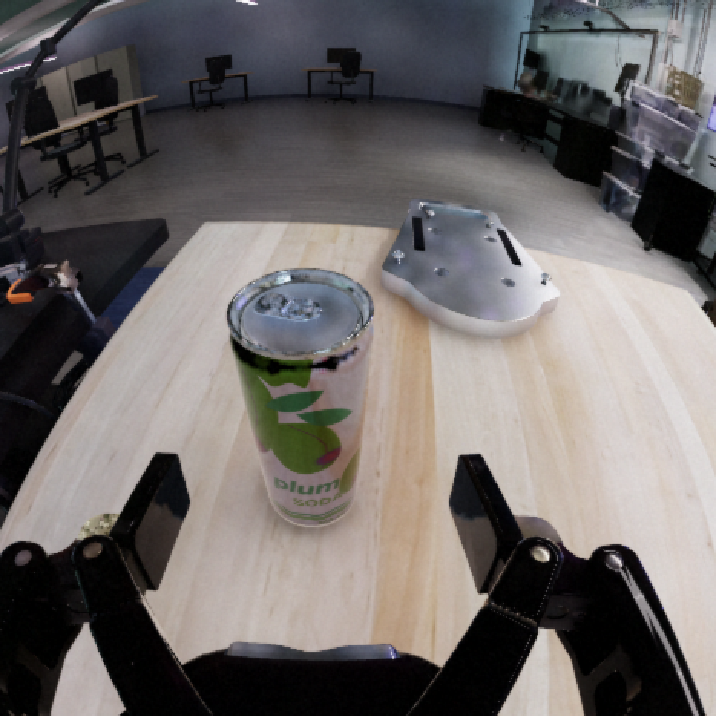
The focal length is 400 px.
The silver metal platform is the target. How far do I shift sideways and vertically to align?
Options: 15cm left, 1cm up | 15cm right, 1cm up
15cm right, 1cm up
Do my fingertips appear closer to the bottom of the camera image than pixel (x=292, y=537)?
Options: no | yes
no
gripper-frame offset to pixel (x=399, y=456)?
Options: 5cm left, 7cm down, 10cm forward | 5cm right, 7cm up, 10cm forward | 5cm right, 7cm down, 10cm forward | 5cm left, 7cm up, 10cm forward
5cm right, 7cm down, 10cm forward
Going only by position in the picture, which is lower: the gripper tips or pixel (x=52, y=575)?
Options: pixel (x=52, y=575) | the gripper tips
pixel (x=52, y=575)
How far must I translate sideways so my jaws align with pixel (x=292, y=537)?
2cm left.
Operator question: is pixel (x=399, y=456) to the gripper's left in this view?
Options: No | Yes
No
